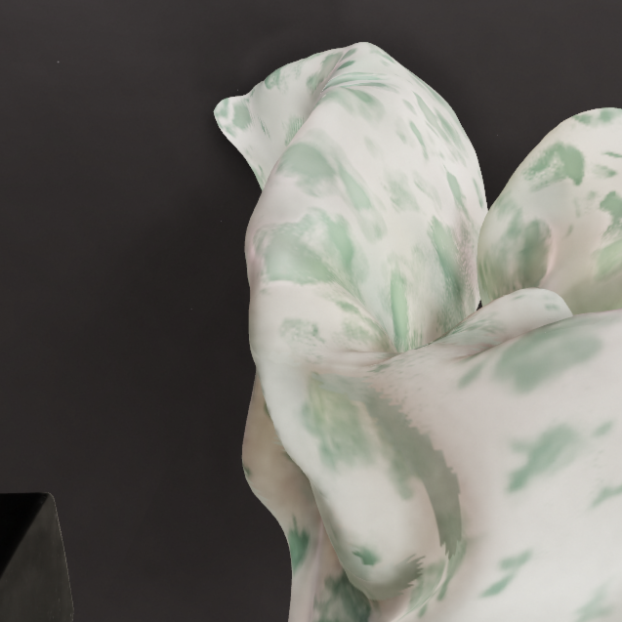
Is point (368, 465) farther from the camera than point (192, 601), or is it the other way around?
point (192, 601)
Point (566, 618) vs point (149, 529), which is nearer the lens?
point (566, 618)
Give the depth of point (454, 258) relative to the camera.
0.19m
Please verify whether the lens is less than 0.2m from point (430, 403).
yes
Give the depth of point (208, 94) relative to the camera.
0.28m
